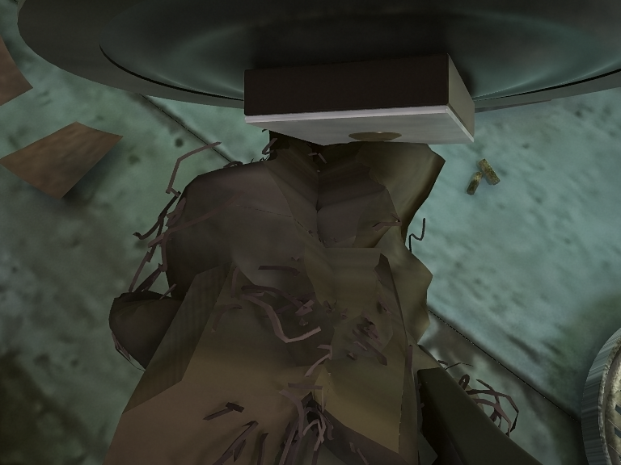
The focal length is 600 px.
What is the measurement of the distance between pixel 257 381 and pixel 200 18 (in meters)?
0.045

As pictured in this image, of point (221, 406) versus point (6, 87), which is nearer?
point (221, 406)

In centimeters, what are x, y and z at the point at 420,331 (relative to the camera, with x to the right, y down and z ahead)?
(2.0, 1.8, 10.6)

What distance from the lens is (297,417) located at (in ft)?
0.232

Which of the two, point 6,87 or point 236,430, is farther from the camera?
point 6,87

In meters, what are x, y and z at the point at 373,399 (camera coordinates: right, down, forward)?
(0.008, 0.020, 0.073)

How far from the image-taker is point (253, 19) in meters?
0.073

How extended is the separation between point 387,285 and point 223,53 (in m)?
0.045

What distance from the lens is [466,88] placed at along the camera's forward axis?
0.332ft

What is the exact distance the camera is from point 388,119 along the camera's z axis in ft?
0.277

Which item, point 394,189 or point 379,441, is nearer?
point 379,441

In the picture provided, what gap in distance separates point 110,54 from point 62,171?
0.228 m

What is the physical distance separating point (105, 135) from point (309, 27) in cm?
26.2

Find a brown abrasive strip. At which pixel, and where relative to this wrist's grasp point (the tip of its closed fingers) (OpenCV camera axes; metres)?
[51, 167], offset (-0.136, -0.060, 0.195)

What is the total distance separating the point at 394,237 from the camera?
11.5cm

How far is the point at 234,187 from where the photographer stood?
0.285 ft

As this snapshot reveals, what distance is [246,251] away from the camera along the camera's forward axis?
8.1cm

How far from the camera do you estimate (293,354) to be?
0.230 ft
